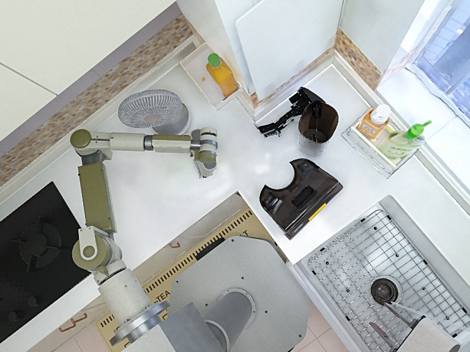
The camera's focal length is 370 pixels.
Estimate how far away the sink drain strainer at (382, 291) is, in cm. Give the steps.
True size ≈ 7.5 cm
Edge pixels: (374, 291), (393, 291)
Size in pixels = 393 - 374 = 19 px
Distance = focal length * true size / size in pixels = 370 * 7.5 / 19 = 146.1 cm
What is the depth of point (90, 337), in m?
2.21
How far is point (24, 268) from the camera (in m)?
1.48
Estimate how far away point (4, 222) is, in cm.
153.0
